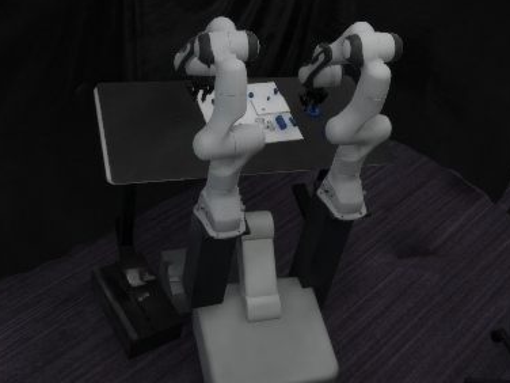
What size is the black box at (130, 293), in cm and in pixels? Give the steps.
True size ≈ 42.3 cm
Edge pixels: (114, 262), (159, 347)
Size in pixels = √((159 − 114)² + (347 − 262)²) = 96 px
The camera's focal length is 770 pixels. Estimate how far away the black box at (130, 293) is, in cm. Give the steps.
Depth = focal length × true size / size in pixels = 770 × 42.3 / 96 = 339.3 cm
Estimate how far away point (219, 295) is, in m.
3.137
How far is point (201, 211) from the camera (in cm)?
282.3
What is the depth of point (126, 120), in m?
3.139
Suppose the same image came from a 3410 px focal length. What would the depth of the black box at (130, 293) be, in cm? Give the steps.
Depth = focal length × true size / size in pixels = 3410 × 42.3 / 96 = 1502.5 cm
